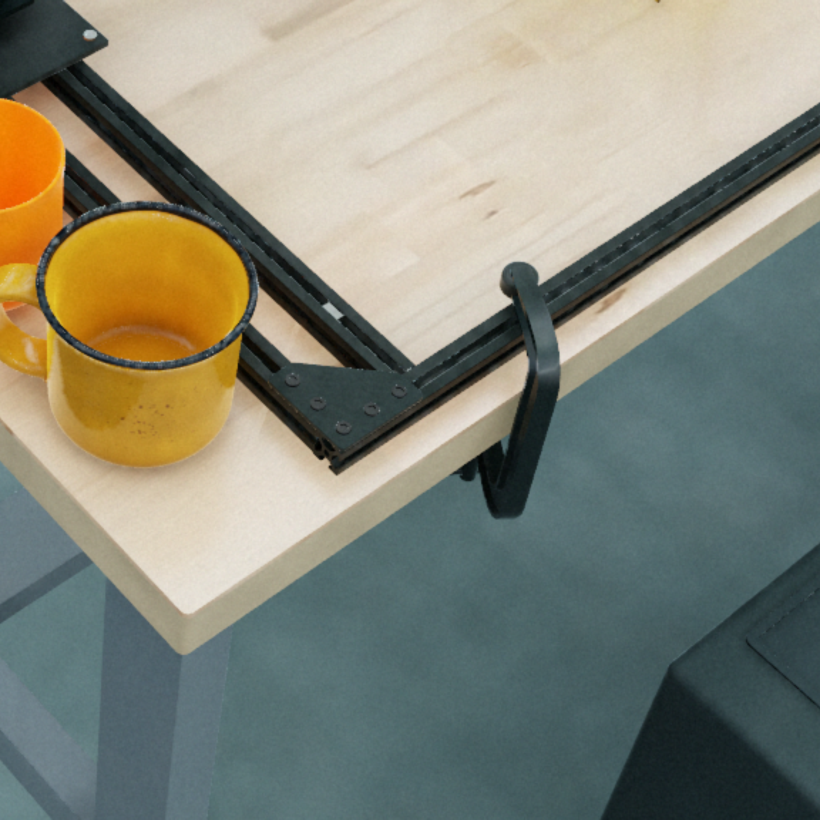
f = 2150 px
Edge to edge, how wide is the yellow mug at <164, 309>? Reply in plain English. The yellow mug at <164, 309> measures 12.9 centimeters across.
